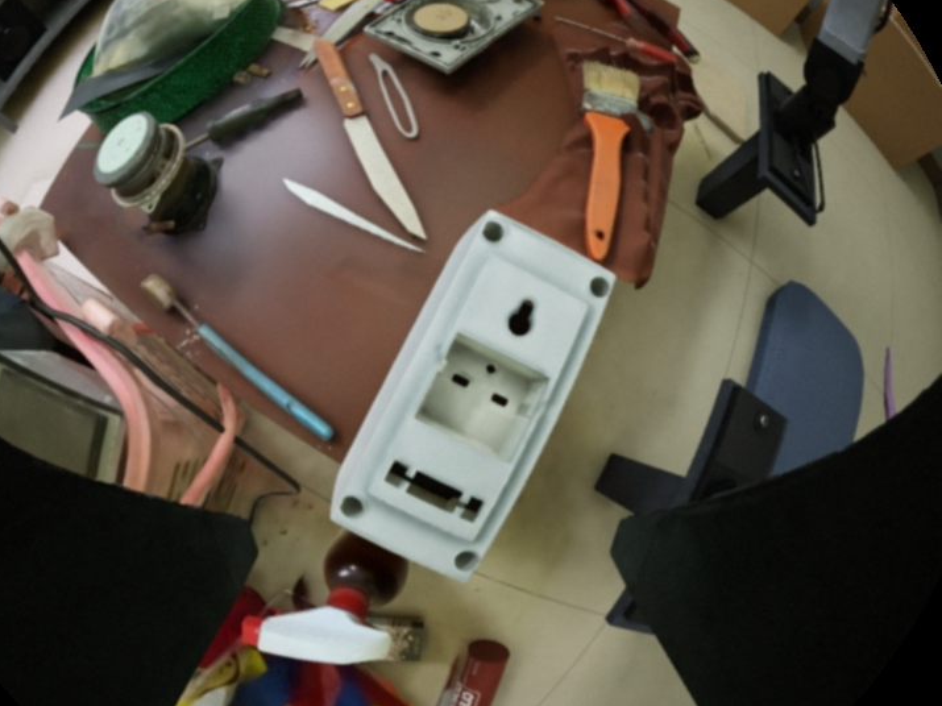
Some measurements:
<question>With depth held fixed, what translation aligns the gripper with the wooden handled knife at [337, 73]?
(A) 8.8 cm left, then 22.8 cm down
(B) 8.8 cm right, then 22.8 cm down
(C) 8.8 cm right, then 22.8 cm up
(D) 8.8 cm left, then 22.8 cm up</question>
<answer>D</answer>
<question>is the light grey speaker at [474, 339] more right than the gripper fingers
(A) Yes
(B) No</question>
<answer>A</answer>
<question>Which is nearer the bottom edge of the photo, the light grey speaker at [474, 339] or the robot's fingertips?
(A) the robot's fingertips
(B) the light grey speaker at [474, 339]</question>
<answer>A</answer>
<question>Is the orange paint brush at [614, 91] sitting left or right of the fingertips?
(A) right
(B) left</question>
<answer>A</answer>
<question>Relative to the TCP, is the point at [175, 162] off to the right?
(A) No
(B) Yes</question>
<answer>A</answer>
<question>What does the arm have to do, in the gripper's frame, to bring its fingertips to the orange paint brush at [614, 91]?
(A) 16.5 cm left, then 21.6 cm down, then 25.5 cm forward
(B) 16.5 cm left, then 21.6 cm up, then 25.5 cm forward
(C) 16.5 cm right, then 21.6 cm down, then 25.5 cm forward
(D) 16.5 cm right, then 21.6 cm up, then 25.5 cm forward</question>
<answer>D</answer>
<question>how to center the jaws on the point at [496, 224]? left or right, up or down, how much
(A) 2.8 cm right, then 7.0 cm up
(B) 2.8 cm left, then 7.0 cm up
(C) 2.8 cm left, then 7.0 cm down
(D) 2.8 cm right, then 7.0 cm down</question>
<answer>A</answer>
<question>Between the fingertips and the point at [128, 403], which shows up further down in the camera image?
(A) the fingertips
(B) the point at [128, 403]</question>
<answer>A</answer>
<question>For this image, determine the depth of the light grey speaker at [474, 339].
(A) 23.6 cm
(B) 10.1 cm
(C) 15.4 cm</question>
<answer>C</answer>
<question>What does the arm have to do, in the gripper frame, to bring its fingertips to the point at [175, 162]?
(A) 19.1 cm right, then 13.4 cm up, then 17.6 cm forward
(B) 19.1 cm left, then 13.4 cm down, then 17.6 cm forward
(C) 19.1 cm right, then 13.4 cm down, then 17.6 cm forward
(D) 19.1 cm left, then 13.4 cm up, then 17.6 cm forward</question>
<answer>D</answer>
